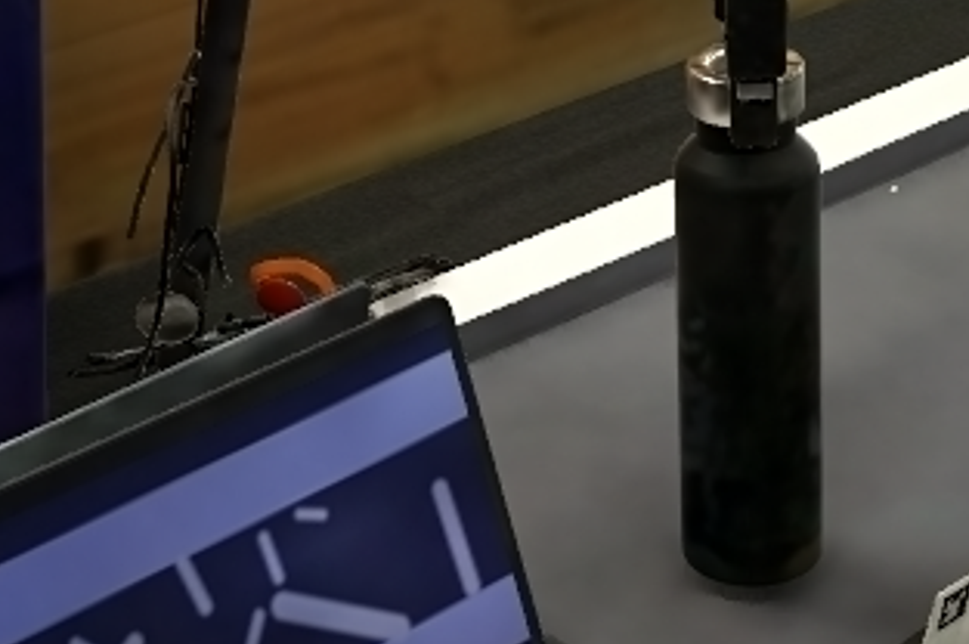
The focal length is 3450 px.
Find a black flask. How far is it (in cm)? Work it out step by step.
Position in the image: (775, 509)
Edge pixels: (678, 353), (823, 351)
Size in the image = sqrt((823 - 678)^2 + (353 - 351)^2) = 145 px
Real size ≈ 7.1 cm
Depth = focal length * real size / size in the image = 3450 * 7.1 / 145 = 168.9 cm
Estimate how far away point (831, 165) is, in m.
2.183
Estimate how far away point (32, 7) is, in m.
3.162
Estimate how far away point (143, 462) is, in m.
1.382
